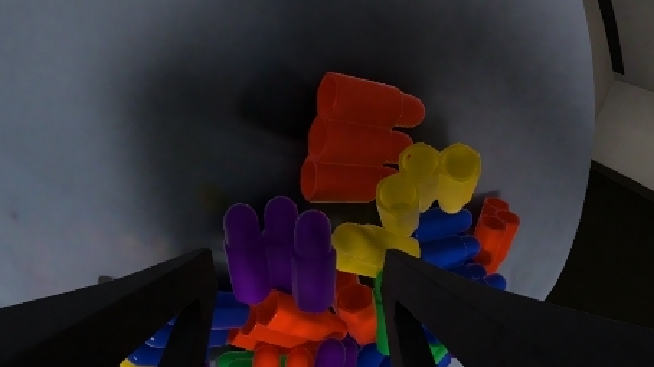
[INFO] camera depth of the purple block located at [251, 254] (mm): 103
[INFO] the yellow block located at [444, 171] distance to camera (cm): 10.0
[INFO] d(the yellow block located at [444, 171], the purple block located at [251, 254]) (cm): 6.9
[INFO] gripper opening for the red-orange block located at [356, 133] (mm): 32
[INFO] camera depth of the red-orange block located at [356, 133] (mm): 99
